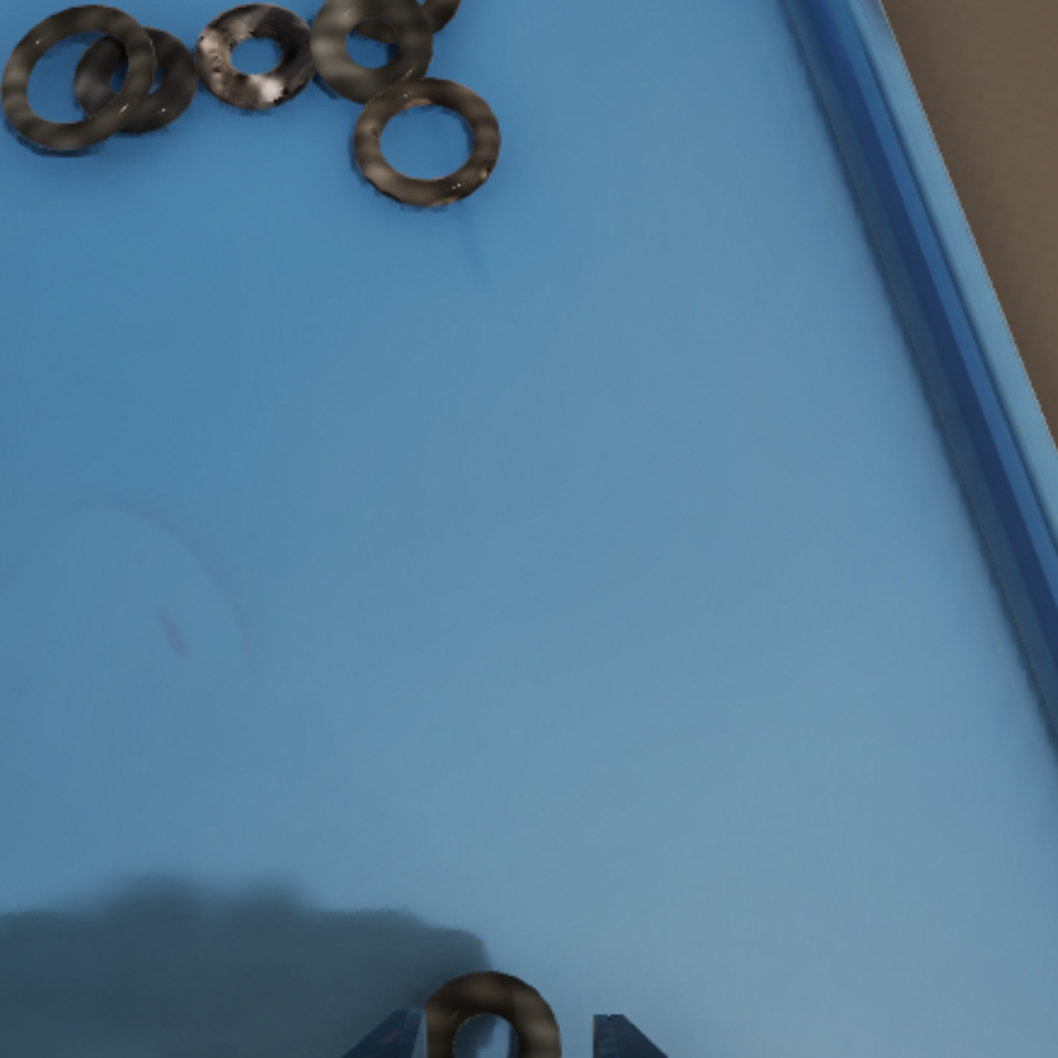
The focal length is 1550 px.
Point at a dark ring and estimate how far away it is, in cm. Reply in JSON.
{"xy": [407, 95], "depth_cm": 18.4}
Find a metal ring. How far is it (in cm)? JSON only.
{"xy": [497, 996], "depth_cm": 15.1}
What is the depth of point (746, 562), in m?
0.168
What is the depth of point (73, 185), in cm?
18.3
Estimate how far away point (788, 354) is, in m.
0.176
